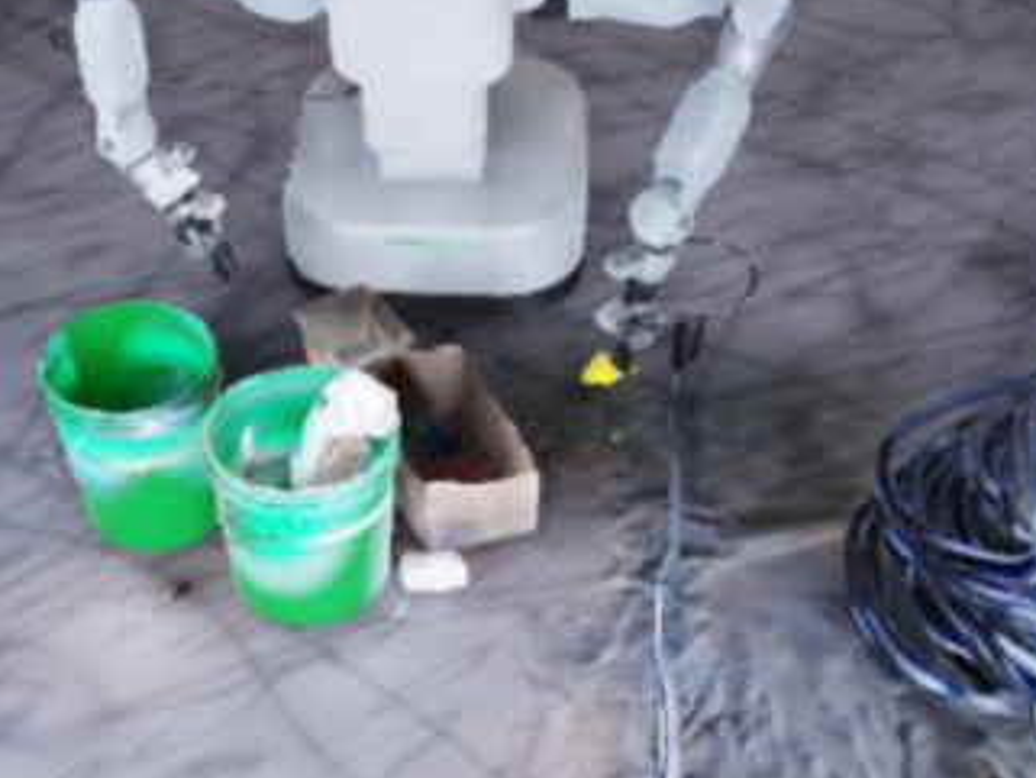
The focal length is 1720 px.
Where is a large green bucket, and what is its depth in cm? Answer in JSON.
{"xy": [117, 395], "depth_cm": 301.8}
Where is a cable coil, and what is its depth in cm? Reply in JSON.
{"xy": [956, 485], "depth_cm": 280.2}
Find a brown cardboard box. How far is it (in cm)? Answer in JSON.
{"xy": [450, 395], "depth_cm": 313.4}
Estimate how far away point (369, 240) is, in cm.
318.2
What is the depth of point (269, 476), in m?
2.908
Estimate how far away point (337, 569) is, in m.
2.730
